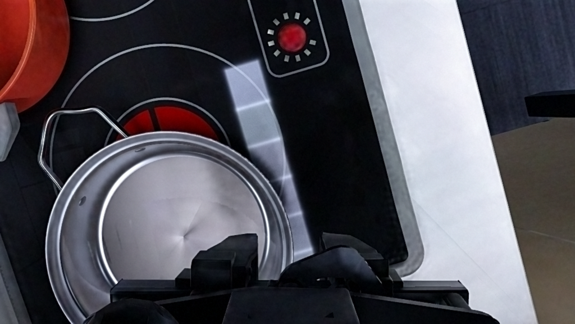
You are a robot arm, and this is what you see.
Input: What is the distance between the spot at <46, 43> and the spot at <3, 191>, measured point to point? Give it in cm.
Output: 7.8 cm
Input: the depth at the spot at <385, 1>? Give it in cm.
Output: 22.6 cm
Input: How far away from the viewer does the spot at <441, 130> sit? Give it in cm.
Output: 23.2 cm
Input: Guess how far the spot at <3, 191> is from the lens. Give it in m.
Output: 0.228 m
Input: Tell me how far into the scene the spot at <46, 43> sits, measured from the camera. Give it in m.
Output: 0.192 m
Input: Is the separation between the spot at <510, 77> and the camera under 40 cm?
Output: no
